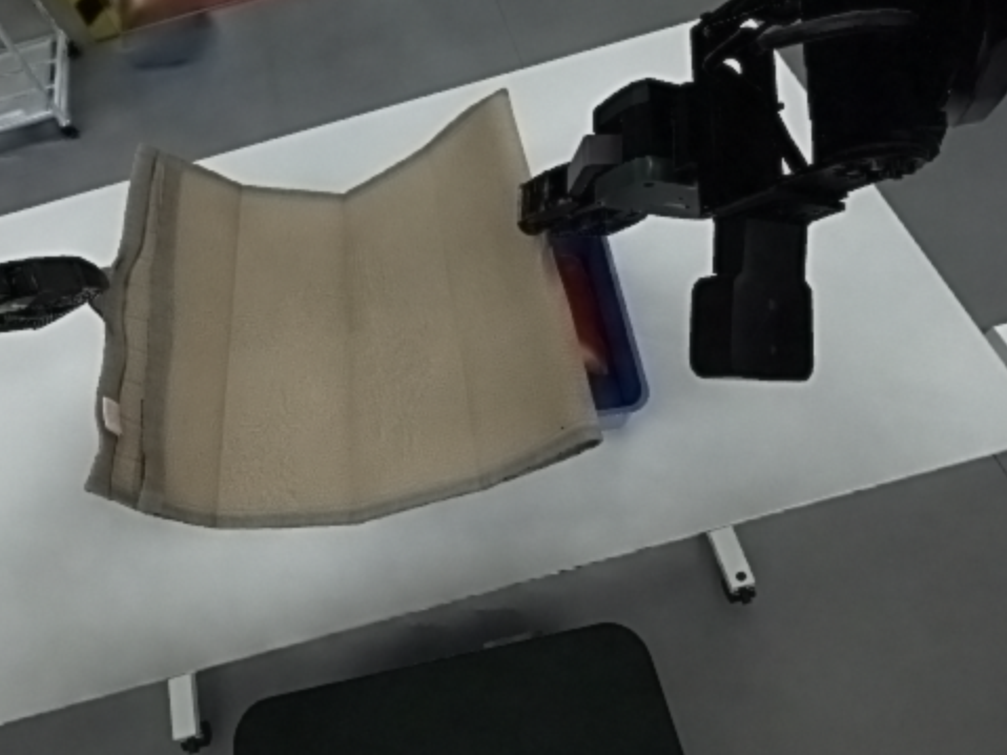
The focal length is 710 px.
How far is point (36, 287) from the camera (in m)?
0.470
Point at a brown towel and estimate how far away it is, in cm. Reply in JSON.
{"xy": [392, 348], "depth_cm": 60.2}
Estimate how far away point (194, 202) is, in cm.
64.3
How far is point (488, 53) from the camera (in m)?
2.086
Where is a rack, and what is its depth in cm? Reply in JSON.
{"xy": [19, 59], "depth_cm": 198.5}
